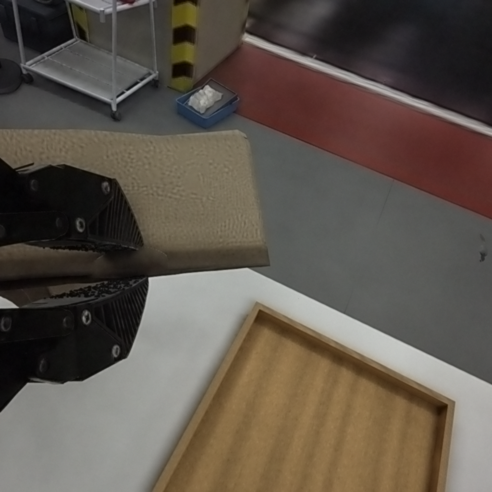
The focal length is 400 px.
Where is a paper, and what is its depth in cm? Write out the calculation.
Location: (202, 108)
Edges: (193, 107), (215, 90)
Size in the image = √((215 − 193)² + (107 − 90)²) = 28 px
True size ≈ 15.1 cm
Depth = focal length × true size ÷ size in the image = 400 × 15.1 ÷ 28 = 215.7 cm
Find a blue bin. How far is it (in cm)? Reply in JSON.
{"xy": [190, 116], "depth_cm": 206.6}
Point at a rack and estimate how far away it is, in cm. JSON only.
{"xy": [114, 73], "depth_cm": 183.5}
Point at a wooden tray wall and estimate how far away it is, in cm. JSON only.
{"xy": [440, 445], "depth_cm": 43.8}
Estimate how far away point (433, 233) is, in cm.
185.4
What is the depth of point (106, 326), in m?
0.155
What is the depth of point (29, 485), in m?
0.373
